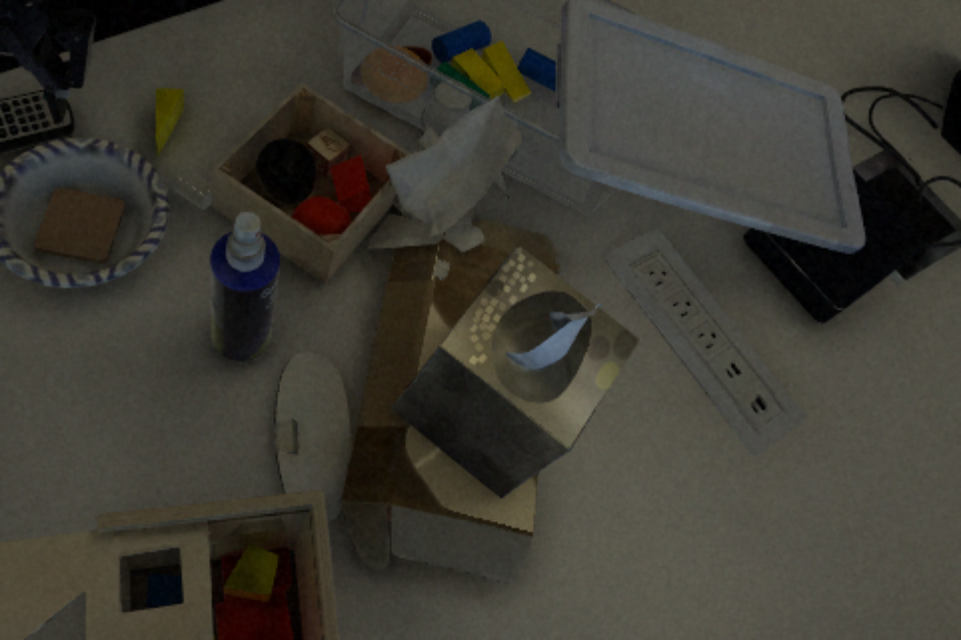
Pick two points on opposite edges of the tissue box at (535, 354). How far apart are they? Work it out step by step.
True size ≈ 16.6 cm
Endpoints: (454, 461), (583, 294)
Size in the image = sqrt((583 - 454)^2 + (461 - 294)^2) = 211 px
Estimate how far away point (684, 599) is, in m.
0.735
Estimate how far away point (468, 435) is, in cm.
65.8
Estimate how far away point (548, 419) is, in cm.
59.7
